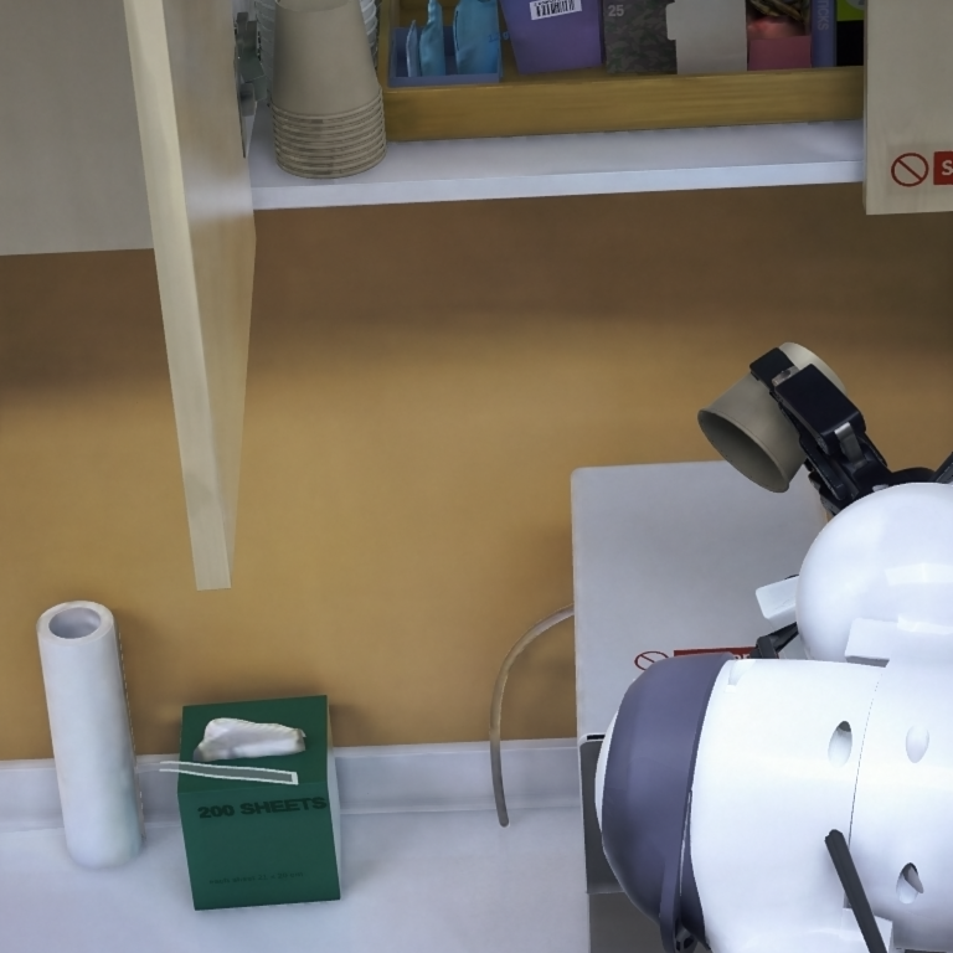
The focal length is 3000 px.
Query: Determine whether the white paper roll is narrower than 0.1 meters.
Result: yep
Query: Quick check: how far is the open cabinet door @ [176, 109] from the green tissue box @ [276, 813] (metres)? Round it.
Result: 1.0
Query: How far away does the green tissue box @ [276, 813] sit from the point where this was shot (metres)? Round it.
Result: 2.3
